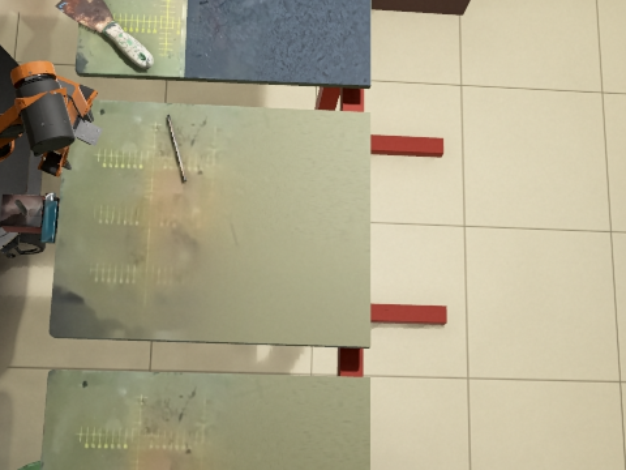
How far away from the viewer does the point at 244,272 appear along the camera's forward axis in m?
1.581

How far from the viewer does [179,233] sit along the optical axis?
158.8 centimetres

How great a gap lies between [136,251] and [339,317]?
34.6cm

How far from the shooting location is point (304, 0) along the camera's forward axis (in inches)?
67.34

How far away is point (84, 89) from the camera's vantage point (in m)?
1.420

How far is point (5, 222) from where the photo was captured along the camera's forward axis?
1.582 metres

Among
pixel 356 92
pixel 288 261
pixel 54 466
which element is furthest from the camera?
pixel 356 92

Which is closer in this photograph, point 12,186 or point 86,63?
point 86,63

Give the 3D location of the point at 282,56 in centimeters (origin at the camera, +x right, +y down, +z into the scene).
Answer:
(-5.3, -30.8, 168.1)

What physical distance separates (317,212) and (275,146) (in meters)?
0.133

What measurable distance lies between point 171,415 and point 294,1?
2.429 ft

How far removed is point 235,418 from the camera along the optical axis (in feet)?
4.998

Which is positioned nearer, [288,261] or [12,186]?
[288,261]

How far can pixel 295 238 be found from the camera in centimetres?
160.2

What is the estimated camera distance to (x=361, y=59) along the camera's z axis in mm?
1692

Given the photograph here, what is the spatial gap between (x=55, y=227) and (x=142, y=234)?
0.466 ft

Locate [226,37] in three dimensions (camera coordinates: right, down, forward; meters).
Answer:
(-0.150, -0.341, 1.681)
